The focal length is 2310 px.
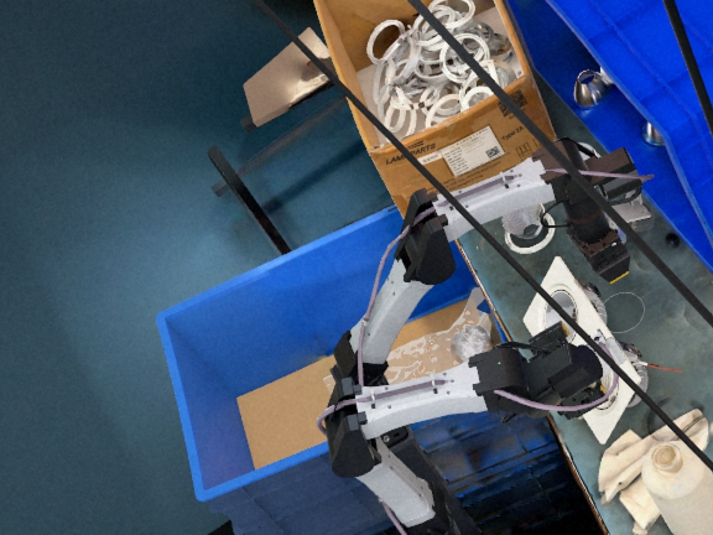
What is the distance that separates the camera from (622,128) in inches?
156.02

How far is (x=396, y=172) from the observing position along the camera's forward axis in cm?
391.4

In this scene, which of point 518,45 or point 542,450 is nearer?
point 518,45

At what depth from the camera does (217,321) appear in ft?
14.55

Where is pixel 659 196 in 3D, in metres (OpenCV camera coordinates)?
(0.506, -0.119, 3.857)

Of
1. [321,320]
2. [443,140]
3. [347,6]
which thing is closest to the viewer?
[443,140]

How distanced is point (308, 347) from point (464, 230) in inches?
41.66

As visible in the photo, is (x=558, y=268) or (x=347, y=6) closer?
(x=558, y=268)

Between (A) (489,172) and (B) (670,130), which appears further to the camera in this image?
(A) (489,172)

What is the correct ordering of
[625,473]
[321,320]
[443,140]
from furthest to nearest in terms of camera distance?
[321,320]
[443,140]
[625,473]

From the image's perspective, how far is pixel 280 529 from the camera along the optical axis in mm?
4260

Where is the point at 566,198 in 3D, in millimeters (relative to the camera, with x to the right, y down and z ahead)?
(327, -107, 3593)

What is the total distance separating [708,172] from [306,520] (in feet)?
3.88

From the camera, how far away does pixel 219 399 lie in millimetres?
4500

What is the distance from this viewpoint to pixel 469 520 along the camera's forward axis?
13.730 ft

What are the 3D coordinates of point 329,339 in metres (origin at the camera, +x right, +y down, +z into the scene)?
(-0.052, 0.143, 4.555)

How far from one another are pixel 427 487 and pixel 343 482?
0.68 m

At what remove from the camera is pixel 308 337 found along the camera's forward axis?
4.54 m

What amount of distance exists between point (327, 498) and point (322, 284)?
44.1 centimetres

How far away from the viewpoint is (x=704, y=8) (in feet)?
11.44

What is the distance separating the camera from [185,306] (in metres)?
4.38

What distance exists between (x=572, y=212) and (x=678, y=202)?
0.982 feet

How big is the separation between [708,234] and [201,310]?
46.71 inches
